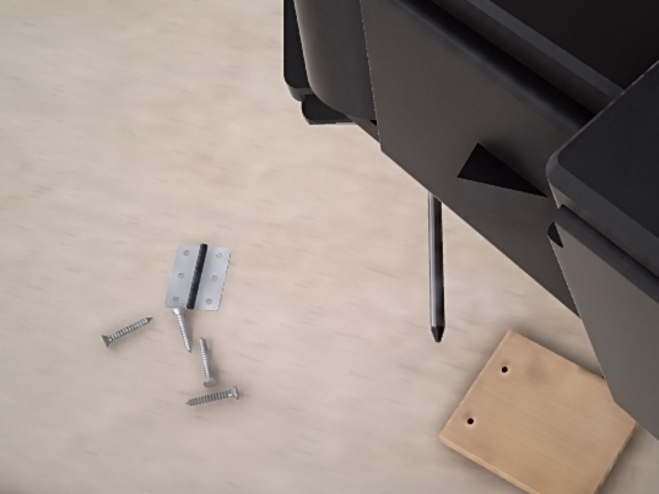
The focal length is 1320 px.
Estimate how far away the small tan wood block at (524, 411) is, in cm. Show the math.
Real size ≈ 7.9 cm
Opposite edges: (474, 382), (614, 464)
Apparent size = sqrt((614 - 474)^2 + (464 - 382)^2) = 162 px
Depth = focal length * real size / apparent size = 1320 * 7.9 / 162 = 64.4 cm
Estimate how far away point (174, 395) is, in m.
0.68
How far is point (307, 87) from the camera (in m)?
0.50
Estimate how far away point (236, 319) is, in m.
0.70
